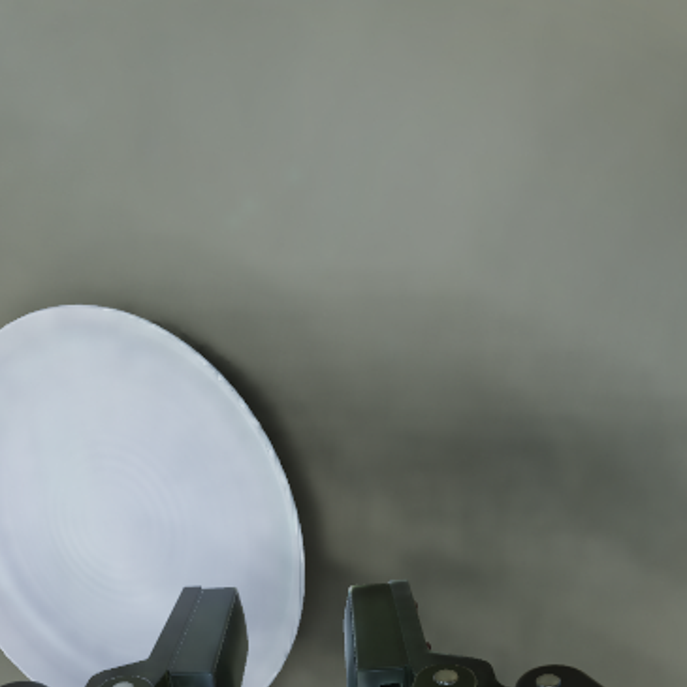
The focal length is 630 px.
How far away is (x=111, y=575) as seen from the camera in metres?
0.25

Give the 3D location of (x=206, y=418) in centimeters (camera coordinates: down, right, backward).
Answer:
(2.8, -5.2, -23.4)

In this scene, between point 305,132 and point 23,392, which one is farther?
point 23,392

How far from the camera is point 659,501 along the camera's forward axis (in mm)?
197

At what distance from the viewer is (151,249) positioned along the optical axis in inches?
9.45

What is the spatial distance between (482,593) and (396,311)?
10.7 cm

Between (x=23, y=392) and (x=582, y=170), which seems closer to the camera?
(x=582, y=170)

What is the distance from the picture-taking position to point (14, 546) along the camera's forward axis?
0.867 ft

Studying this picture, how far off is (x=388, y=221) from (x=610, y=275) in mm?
78

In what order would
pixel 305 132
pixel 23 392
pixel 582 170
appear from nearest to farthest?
pixel 582 170
pixel 305 132
pixel 23 392

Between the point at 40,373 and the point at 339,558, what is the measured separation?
0.490 ft

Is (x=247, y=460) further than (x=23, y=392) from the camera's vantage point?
No

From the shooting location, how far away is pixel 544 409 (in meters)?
0.21

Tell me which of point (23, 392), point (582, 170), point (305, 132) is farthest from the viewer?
point (23, 392)

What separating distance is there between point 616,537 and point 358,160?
161mm

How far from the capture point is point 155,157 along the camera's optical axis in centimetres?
23.8

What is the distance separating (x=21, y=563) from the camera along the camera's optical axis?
10.38 inches

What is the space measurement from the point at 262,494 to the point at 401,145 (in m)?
0.14

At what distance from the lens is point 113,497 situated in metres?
0.25

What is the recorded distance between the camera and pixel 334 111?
220 millimetres

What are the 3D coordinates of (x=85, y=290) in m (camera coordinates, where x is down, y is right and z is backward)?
(-0.023, -0.107, -0.249)

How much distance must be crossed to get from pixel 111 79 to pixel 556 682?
0.865 feet

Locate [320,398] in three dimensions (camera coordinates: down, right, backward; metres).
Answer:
(0.020, -0.008, -0.226)
